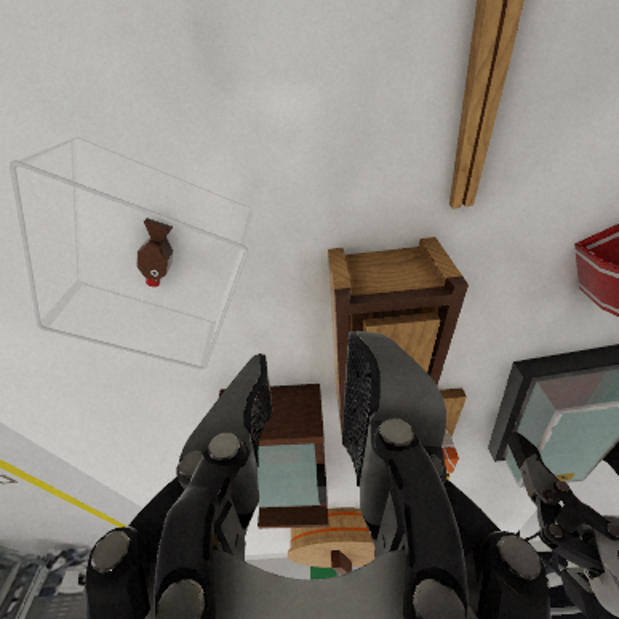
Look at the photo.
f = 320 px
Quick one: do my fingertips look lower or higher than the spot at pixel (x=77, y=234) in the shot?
Lower
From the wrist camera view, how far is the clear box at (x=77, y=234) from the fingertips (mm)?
148 mm
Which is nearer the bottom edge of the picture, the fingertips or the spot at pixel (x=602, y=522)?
The spot at pixel (x=602, y=522)
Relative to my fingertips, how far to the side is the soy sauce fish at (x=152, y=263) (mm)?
Left 84 mm
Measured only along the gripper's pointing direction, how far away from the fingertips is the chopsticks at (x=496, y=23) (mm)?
64 mm
